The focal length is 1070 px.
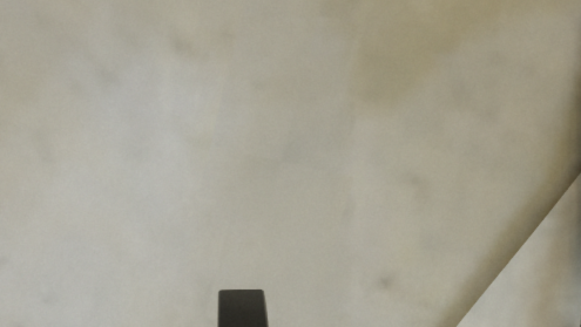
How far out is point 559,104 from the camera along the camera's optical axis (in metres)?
0.229

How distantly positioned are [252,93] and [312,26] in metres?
0.019

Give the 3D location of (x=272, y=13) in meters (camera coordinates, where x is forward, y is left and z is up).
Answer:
(0.219, 0.004, 0.031)

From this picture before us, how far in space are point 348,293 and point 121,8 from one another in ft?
0.264

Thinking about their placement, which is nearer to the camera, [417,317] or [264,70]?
[264,70]

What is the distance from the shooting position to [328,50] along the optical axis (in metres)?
0.222

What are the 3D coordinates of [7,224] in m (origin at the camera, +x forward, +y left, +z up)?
(0.229, 0.061, -0.013)

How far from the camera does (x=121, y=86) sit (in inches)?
8.72

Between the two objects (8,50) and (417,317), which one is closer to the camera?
(8,50)

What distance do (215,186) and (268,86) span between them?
0.025 metres

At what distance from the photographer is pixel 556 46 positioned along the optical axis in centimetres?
22.5

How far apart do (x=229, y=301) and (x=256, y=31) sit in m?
0.079

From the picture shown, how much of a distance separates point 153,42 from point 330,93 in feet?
0.126

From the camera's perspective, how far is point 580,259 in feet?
0.781

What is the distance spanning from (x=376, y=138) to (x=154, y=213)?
0.165 ft

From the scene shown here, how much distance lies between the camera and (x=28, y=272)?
9.18 inches

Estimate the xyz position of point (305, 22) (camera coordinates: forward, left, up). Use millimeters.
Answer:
(220, -3, 29)

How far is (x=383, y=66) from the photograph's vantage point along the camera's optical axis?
0.224m

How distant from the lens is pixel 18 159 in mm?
225

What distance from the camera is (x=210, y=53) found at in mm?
220
